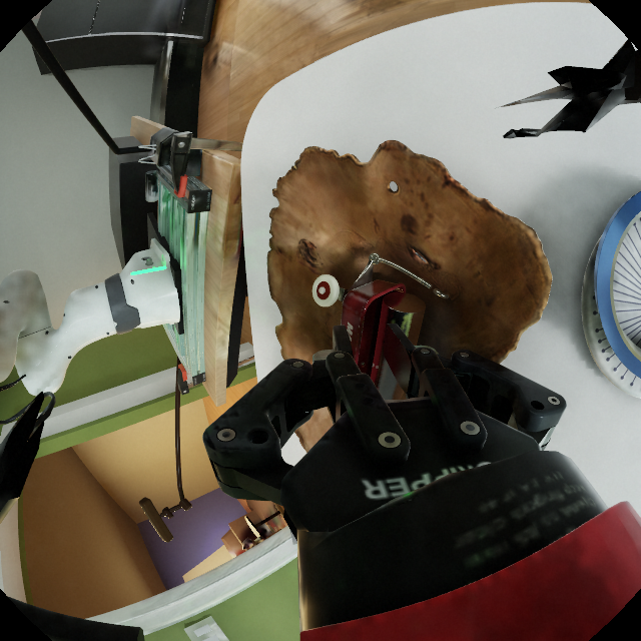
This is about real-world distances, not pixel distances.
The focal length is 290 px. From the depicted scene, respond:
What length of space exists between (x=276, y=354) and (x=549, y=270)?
34.3cm

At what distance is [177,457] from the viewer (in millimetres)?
735

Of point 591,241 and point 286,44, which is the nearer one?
point 591,241

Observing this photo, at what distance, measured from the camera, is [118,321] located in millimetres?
456

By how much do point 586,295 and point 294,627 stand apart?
45.92 inches

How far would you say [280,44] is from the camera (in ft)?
3.648

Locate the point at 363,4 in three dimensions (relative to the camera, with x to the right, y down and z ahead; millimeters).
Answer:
(186, -1379, 695)

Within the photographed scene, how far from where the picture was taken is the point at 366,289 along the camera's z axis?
0.177 m

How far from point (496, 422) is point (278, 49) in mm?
1952

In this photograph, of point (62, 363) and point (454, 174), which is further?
point (62, 363)

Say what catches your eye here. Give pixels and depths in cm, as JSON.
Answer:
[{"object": "blue round ring", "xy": [610, 239], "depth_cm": 7.9}]

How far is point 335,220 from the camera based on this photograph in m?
0.203

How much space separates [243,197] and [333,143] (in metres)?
0.178

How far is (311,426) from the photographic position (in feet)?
0.967

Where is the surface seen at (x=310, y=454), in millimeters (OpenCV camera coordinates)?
(-3, 38, 75)

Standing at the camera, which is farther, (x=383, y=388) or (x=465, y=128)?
(x=383, y=388)

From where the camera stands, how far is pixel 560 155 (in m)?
0.100

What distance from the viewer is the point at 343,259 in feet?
0.719
